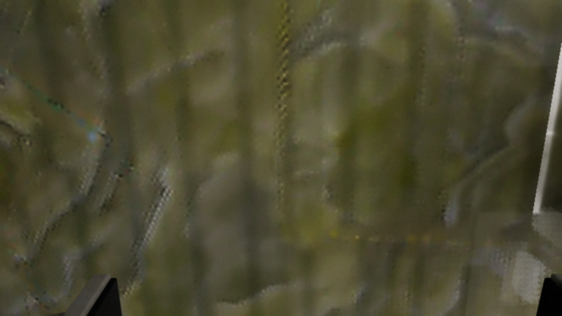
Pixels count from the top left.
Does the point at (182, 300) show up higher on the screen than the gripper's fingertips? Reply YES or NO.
NO.
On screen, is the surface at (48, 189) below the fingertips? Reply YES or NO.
NO.
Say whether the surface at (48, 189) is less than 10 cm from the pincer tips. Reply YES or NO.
NO.
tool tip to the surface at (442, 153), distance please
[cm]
19.6 cm.
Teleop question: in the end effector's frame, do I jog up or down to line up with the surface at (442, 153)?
Down.
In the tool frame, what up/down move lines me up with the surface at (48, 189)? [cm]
5.0 cm down.
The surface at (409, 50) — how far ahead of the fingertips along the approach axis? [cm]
17.0 cm.
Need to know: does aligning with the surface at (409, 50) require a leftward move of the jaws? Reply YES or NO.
NO.
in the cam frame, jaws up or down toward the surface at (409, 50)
Up.
